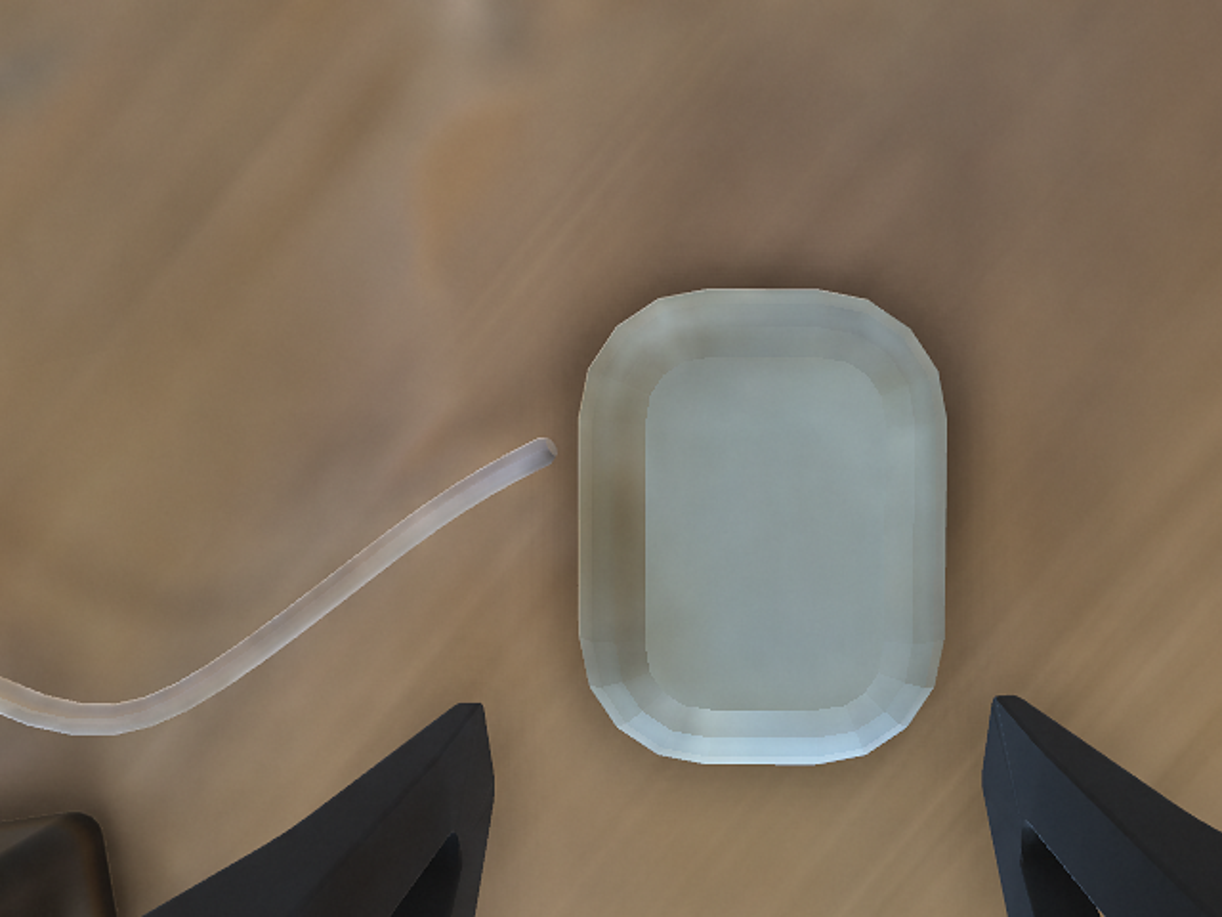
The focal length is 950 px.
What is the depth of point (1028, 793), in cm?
9.9
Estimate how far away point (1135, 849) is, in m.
0.075
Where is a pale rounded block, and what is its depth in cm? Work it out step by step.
Position in the image: (694, 444)
Edge pixels: (762, 288), (762, 763)
Span in the image = 763 - 288 = 475 px
True span ~ 5.5 cm
Distance = focal length * true span / span in the image = 950 * 5.5 / 475 = 11.0 cm
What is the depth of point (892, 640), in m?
0.108
